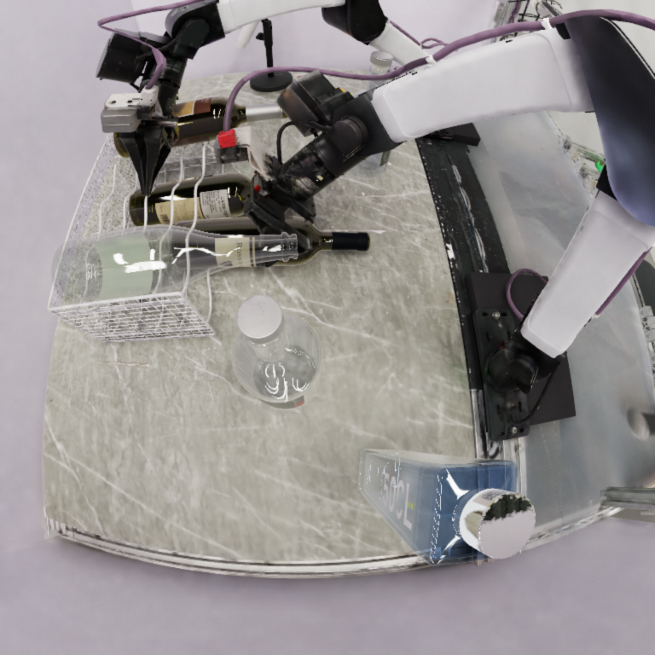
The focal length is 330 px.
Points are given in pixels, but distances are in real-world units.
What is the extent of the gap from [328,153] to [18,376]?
57.5cm

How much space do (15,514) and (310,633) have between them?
478mm

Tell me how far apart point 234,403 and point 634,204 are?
0.474m

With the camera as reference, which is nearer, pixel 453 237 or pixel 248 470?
pixel 248 470

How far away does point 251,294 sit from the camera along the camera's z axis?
1.600ft

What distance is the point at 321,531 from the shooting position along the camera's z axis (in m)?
0.381

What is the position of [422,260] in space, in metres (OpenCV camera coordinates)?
(0.157, -0.111, 0.519)

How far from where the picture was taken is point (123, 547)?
360 mm

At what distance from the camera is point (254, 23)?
0.517 metres

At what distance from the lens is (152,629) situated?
0.202 m

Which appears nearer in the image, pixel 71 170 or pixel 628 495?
pixel 628 495

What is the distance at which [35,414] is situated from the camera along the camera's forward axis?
1.280ft

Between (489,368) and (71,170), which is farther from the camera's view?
(71,170)

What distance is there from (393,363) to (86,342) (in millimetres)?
503

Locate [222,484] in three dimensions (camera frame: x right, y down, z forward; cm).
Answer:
(-14.4, 21.3, 39.6)

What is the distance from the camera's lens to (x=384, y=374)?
45.5 cm

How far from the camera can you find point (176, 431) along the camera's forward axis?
0.416 meters
